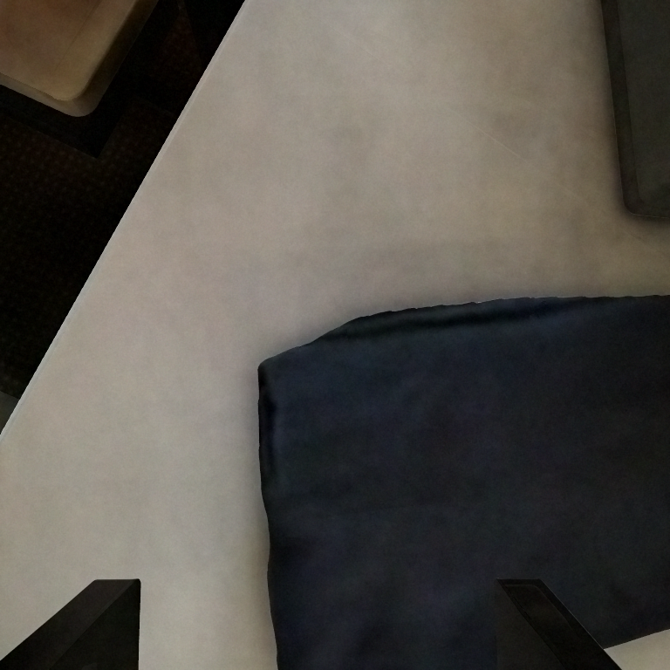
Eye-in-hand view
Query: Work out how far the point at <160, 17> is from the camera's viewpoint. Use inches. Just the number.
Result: 36.8
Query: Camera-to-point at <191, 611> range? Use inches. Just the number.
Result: 6.0
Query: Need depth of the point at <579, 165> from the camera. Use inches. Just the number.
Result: 7.5
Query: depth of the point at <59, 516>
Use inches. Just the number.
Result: 5.9
